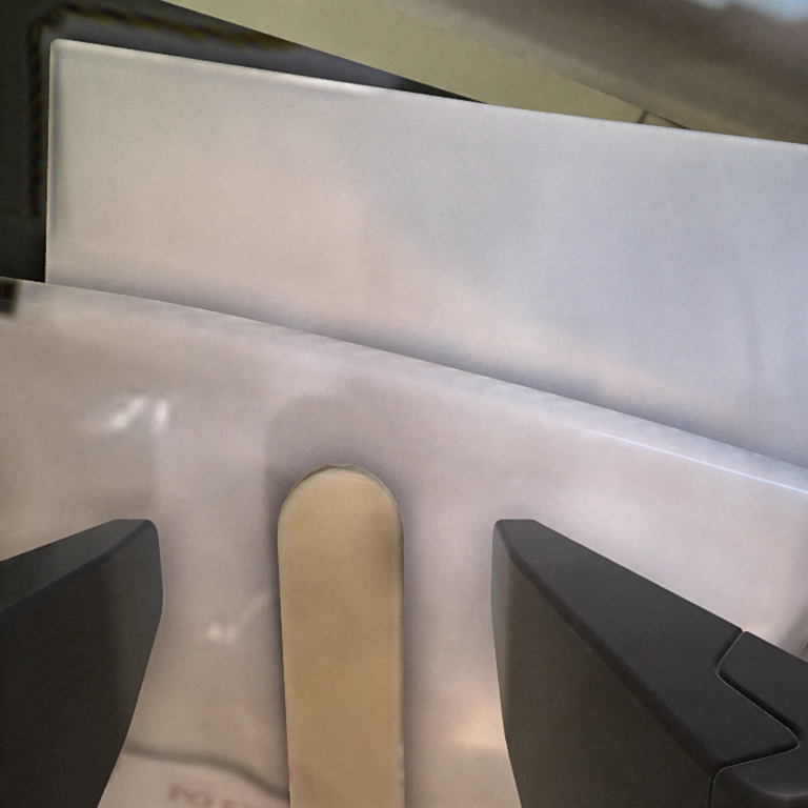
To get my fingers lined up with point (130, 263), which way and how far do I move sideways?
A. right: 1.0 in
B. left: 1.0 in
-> B
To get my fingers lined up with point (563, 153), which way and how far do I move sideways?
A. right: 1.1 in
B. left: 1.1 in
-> A
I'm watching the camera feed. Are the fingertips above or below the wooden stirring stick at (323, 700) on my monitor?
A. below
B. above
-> B
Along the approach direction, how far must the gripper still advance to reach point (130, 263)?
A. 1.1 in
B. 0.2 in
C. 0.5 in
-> A
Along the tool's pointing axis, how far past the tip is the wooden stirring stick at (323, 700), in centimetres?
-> 0.6 cm
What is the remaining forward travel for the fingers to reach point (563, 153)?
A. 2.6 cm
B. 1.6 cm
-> A
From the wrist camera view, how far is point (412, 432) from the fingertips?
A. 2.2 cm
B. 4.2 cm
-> A
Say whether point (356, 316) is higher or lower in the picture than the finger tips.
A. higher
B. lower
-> A
